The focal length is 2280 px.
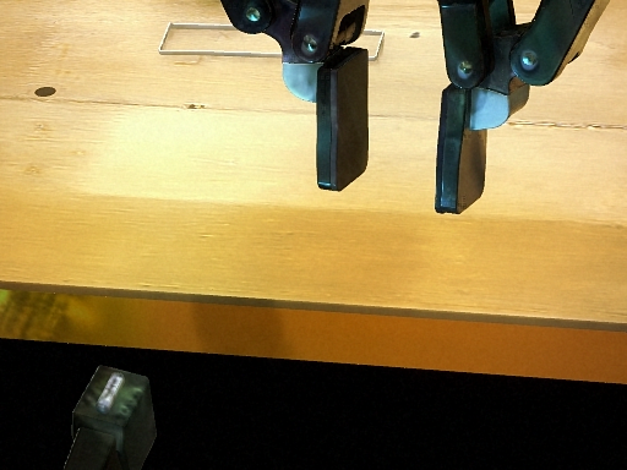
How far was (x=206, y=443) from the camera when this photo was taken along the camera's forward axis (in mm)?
1946

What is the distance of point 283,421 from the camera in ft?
6.285

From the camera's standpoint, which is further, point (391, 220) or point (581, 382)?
point (581, 382)

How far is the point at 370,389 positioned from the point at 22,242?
3.717 feet

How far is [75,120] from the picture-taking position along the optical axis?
983mm

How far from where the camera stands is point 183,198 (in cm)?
92.1

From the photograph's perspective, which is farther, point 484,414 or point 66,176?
point 484,414

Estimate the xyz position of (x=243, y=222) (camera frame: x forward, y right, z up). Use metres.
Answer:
(0.902, -0.028, 0.005)

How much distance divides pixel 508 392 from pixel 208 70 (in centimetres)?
96.6

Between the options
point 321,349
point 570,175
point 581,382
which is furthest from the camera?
point 581,382

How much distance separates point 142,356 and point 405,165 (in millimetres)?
1018

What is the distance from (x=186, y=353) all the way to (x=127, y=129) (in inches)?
36.85

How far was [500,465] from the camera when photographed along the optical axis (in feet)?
6.496

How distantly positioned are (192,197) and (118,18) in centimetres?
17.3

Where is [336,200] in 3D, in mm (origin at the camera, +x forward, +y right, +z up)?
(912, 9, 14)

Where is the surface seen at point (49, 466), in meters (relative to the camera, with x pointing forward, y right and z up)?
(2.046, -0.237, -0.208)

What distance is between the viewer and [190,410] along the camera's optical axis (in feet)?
6.331

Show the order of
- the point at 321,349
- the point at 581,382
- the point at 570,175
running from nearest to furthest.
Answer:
the point at 321,349
the point at 570,175
the point at 581,382

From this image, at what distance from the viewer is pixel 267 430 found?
6.329 ft

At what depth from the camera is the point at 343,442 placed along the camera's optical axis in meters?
1.905

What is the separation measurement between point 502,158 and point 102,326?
18.0 centimetres

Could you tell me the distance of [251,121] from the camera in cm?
97.2

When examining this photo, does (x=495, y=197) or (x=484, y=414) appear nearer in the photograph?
(x=495, y=197)
